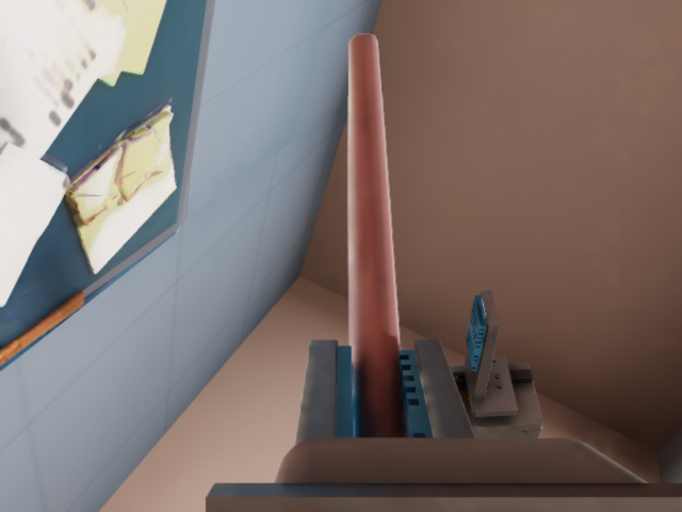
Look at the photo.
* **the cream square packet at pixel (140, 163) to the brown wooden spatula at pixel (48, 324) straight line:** 13.4 cm
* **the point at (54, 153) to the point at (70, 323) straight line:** 170.5 cm
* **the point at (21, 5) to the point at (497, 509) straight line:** 34.5 cm
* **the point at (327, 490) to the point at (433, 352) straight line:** 10.0 cm
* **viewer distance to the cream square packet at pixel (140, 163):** 44.5 cm
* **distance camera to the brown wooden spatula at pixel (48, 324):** 44.1 cm
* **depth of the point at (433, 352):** 12.6 cm
